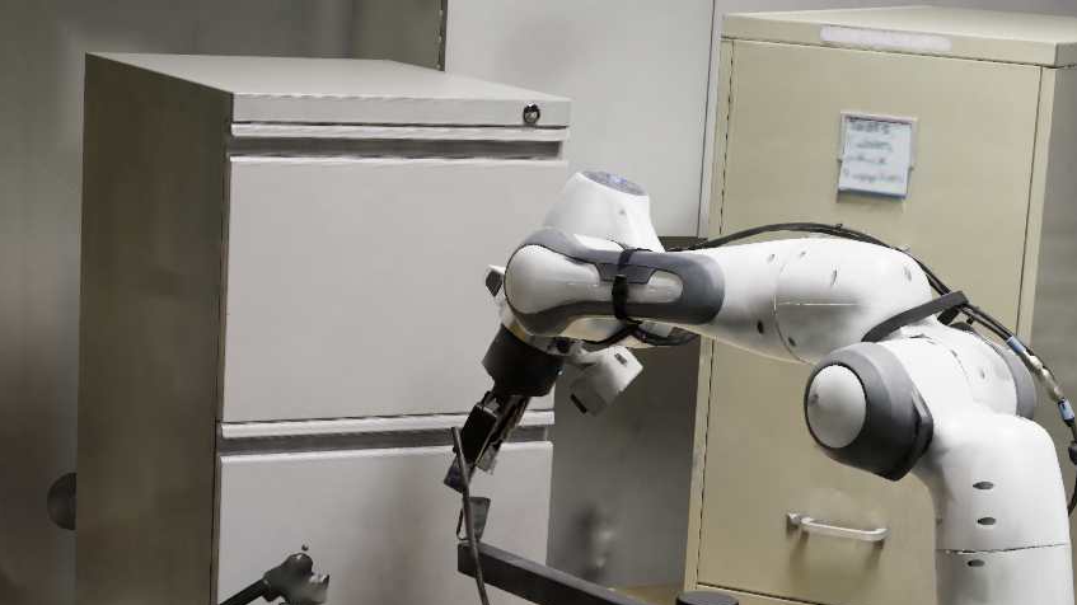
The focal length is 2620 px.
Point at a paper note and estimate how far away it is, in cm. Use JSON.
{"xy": [888, 155], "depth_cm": 283.4}
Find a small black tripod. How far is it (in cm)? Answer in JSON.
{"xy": [296, 567], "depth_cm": 259.2}
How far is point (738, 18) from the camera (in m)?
2.884
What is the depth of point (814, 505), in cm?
294.9
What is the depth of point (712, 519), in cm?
300.6
